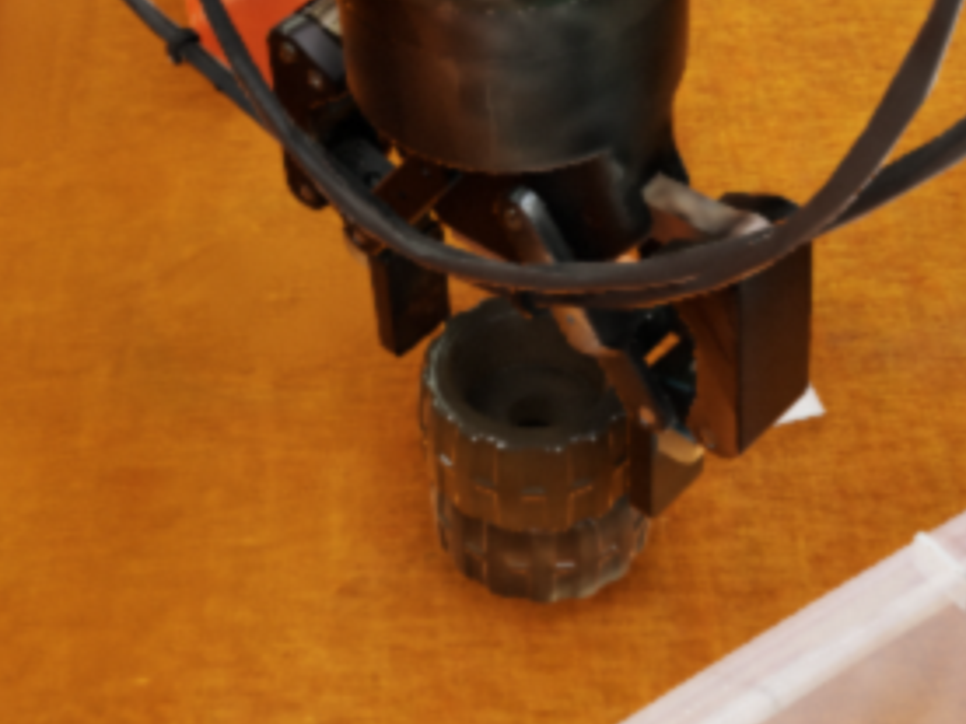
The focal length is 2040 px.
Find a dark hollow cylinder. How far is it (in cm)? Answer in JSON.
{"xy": [505, 568], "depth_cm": 53.9}
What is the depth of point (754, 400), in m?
0.44
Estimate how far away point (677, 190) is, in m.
0.44
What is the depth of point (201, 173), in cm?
69.0
